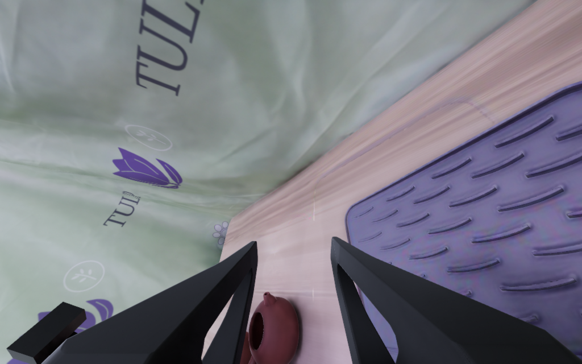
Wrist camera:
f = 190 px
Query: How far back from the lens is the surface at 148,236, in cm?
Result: 60.6 cm.
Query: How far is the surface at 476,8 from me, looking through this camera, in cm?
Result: 18.3 cm.
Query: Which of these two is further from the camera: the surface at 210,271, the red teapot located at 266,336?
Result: The red teapot located at 266,336.
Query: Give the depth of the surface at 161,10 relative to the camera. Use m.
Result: 0.183 m.
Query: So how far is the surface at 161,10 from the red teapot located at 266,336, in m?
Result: 0.377 m.
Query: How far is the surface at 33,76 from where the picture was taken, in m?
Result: 0.223 m.
